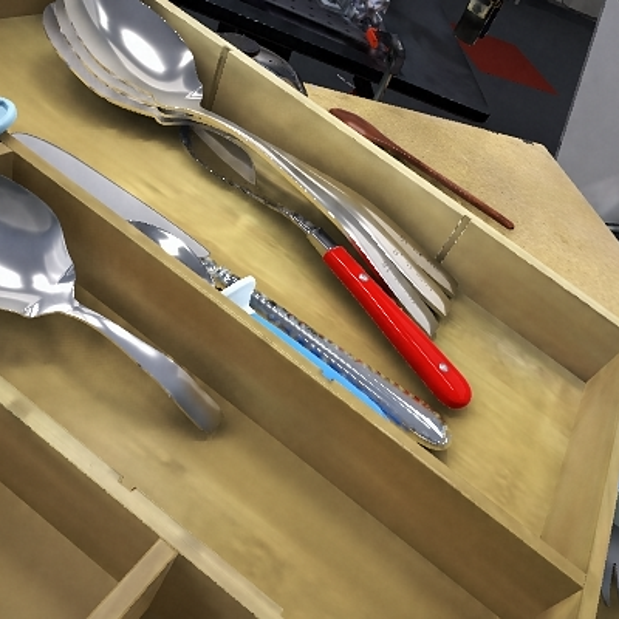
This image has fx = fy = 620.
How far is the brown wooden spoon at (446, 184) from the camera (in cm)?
65.5
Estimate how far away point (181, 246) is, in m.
0.239
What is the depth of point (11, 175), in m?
0.209
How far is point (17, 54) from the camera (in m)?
0.301
